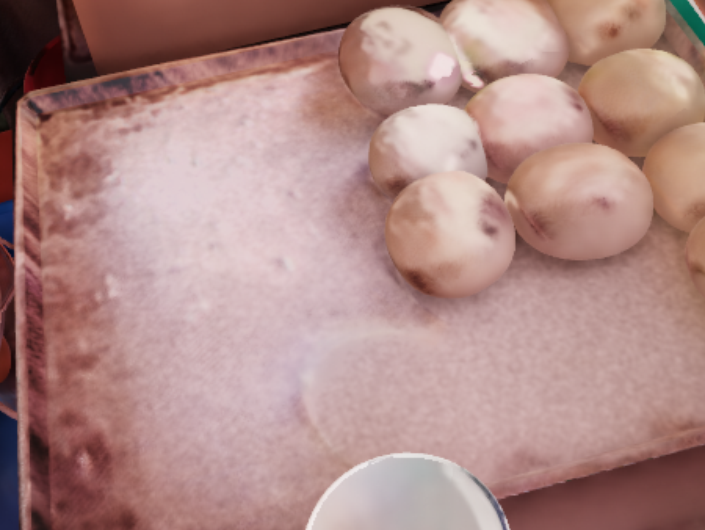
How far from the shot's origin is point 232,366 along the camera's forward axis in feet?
1.69

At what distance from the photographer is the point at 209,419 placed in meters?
0.50

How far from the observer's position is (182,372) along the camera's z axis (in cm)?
51.4

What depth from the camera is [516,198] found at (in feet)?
1.72

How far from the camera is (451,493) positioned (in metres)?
0.39

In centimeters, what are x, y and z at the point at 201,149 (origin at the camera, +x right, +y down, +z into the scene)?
(-9.5, -7.2, 61.1)

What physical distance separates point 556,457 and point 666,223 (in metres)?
0.16

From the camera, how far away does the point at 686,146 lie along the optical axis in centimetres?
53.7

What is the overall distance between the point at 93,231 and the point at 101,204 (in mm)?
21

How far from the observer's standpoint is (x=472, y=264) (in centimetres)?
50.6

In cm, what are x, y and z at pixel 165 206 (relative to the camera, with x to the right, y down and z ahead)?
(-11.3, -3.5, 58.6)

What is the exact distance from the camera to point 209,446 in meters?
0.49

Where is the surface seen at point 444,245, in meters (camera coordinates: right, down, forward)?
(0.049, -0.010, 0.508)

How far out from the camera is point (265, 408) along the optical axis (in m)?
0.50

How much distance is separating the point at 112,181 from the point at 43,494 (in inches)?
8.22

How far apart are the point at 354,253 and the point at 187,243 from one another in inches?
3.92
